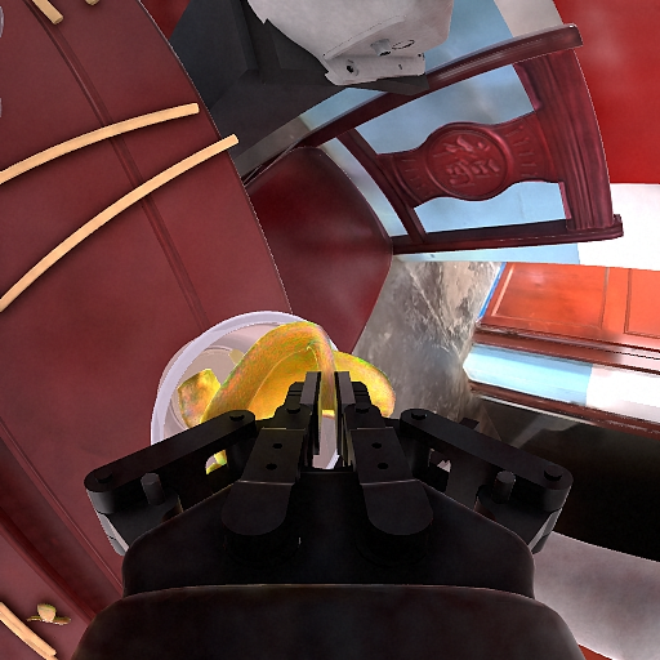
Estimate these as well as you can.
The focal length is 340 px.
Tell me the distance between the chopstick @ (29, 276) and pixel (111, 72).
5.5 inches.

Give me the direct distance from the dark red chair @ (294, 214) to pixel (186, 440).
23.3 inches.

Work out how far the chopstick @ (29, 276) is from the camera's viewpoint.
5.4 inches.

